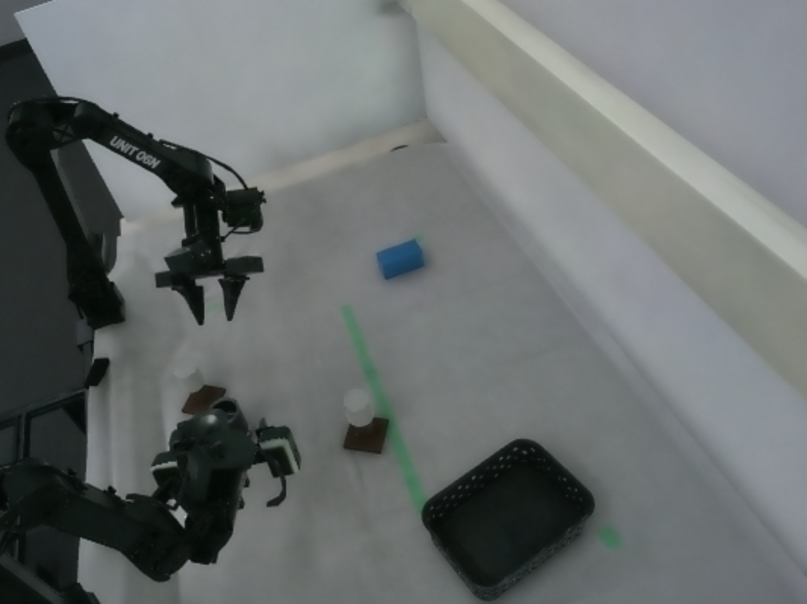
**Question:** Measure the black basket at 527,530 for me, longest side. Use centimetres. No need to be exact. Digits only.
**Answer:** 20

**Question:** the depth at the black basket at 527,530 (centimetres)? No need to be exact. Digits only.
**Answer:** 88

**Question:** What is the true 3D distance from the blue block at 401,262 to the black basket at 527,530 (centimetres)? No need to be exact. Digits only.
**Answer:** 54

